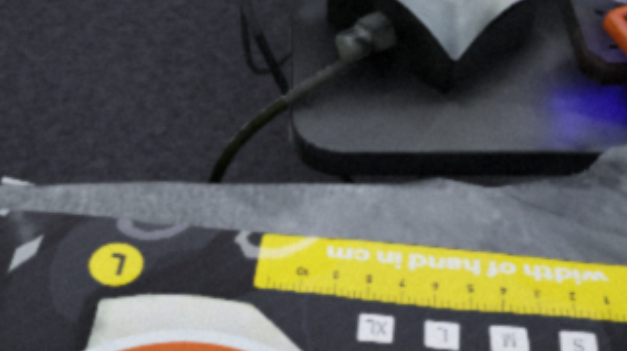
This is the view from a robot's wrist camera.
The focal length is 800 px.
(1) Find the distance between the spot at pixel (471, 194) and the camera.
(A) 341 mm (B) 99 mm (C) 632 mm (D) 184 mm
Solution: A
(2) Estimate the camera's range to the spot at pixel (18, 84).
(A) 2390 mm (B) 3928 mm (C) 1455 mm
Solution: C
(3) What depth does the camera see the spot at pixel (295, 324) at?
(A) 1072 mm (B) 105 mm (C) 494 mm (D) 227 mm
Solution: D
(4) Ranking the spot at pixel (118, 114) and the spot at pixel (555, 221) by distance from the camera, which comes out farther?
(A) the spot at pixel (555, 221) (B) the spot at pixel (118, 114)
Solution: B
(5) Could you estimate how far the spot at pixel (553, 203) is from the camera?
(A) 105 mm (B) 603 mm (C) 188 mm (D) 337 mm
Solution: D
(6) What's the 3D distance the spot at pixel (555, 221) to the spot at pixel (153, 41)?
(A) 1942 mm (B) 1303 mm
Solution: B
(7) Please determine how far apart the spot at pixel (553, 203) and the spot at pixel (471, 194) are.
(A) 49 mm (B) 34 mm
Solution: B
